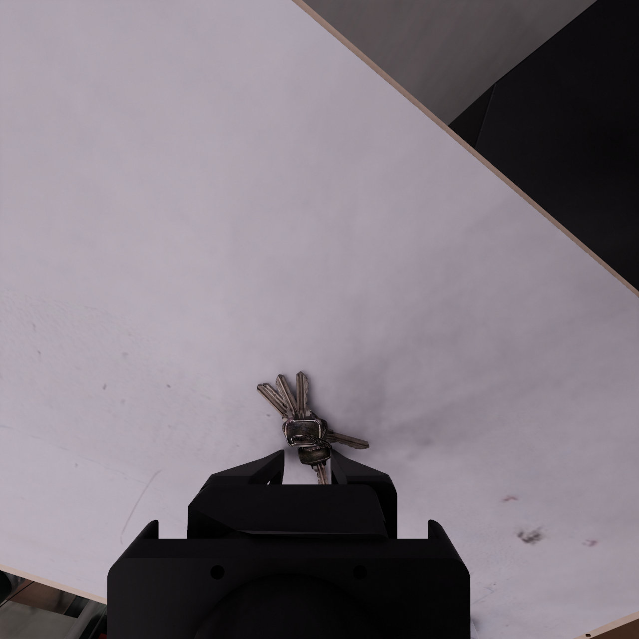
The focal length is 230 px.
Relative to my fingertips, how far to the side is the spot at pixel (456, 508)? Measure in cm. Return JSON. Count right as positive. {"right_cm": 11.8}
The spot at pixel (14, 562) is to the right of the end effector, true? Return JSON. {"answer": false}
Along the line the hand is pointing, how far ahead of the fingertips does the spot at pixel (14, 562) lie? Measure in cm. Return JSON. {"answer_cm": 6.8}
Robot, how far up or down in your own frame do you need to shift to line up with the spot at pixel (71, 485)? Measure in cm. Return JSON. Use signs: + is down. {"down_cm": 3.6}
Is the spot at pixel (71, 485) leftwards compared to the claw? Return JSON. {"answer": true}
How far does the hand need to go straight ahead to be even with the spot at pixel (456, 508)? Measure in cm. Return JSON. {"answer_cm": 1.9}
